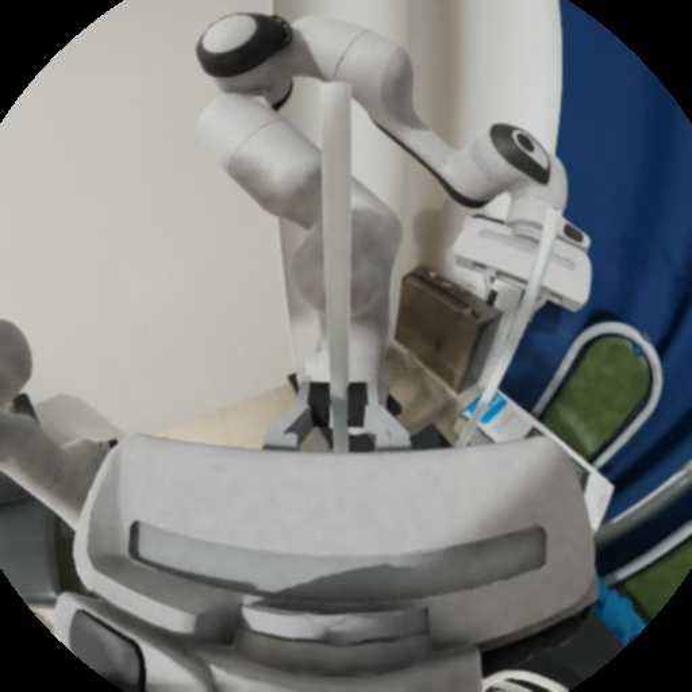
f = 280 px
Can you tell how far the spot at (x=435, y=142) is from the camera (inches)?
Its depth is about 14.2 inches.
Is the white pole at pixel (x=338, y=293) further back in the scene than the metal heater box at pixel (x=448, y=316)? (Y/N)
N
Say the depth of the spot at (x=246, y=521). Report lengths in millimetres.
Its depth is about 74 millimetres.
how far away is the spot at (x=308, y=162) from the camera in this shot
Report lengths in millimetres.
I'd say 281 millimetres.
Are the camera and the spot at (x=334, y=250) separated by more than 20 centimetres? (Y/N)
N
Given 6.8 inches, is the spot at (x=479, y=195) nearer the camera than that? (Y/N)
N
